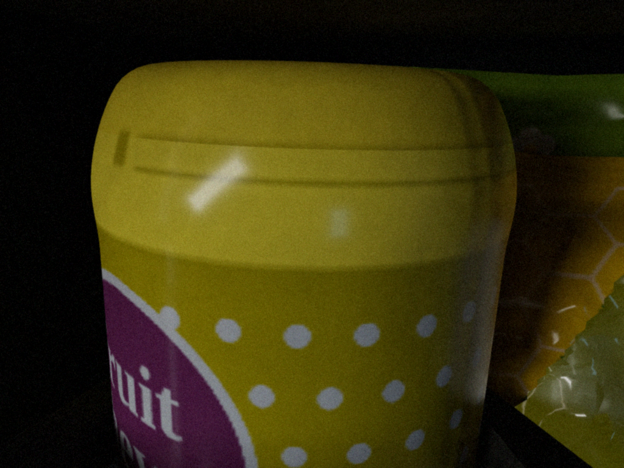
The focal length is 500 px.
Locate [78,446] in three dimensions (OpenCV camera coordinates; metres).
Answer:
(-0.030, 0.027, 0.064)

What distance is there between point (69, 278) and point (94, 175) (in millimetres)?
42

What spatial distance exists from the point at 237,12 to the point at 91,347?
0.228ft

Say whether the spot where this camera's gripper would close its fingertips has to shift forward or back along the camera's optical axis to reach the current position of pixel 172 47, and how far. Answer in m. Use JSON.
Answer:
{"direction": "forward", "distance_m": 0.023}

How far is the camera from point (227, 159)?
0.05 meters

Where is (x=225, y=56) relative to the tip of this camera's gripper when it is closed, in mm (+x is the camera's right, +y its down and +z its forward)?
(-18, -71, 21)

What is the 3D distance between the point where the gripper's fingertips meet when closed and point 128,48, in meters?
0.08

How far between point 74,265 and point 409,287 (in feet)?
0.23

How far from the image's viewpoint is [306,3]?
6.7cm

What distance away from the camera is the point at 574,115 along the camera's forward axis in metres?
0.09

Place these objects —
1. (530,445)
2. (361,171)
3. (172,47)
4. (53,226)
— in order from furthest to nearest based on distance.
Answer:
(172,47) > (53,226) > (530,445) > (361,171)

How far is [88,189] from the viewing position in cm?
9.6

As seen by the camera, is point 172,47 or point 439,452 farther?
point 172,47

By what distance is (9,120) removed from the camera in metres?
0.08

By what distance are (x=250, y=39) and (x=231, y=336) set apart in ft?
0.26

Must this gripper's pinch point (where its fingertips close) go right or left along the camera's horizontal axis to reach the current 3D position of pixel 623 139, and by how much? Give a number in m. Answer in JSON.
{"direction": "right", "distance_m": 0.059}

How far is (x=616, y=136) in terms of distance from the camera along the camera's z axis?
0.300ft

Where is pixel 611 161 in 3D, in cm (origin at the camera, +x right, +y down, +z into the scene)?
(5.4, -1.3, 9.0)

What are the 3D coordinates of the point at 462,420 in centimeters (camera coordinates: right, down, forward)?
(1.8, 2.3, 6.2)

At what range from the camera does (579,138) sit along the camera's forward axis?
0.306 ft

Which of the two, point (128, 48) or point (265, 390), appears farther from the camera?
point (128, 48)

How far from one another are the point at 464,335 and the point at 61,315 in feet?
0.23

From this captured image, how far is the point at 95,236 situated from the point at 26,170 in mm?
21

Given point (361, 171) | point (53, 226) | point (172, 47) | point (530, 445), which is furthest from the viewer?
point (172, 47)

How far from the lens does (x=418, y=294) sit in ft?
0.17

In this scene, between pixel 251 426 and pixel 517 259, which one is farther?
pixel 517 259

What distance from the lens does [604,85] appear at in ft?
0.30
